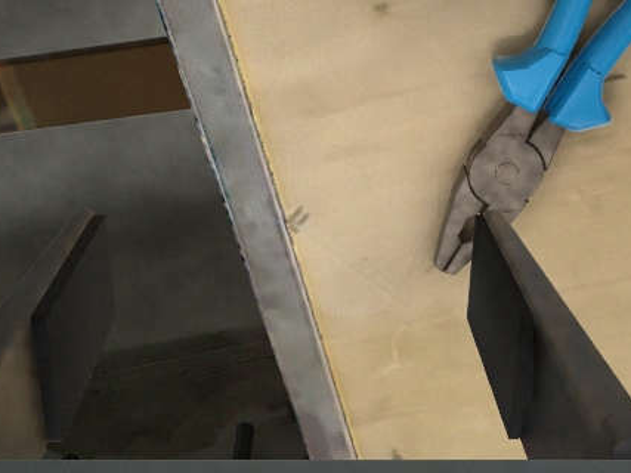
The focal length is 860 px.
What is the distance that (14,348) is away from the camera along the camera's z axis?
0.494 feet

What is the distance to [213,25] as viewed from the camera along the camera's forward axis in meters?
0.343

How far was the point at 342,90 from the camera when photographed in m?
0.354

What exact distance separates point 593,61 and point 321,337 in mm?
173

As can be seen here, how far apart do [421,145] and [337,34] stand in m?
0.059

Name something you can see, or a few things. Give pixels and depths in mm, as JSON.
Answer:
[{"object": "blue handled pliers", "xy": [519, 150], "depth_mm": 350}]

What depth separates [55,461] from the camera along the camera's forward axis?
0.354ft

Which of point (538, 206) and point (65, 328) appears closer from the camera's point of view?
point (65, 328)

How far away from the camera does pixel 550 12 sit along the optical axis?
33.8 centimetres

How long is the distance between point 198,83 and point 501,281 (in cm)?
20.9

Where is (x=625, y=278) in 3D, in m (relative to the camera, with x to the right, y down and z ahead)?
(0.140, 0.019, 0.390)

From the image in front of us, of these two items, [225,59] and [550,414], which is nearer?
[550,414]

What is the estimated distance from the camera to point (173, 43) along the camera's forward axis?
347 mm

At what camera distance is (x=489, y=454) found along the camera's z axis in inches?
17.23

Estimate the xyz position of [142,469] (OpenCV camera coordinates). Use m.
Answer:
(-0.021, 0.029, 0.106)

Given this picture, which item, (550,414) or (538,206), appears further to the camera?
(538,206)

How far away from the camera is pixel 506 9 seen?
33.8 centimetres

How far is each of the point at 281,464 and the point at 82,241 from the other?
0.100 meters
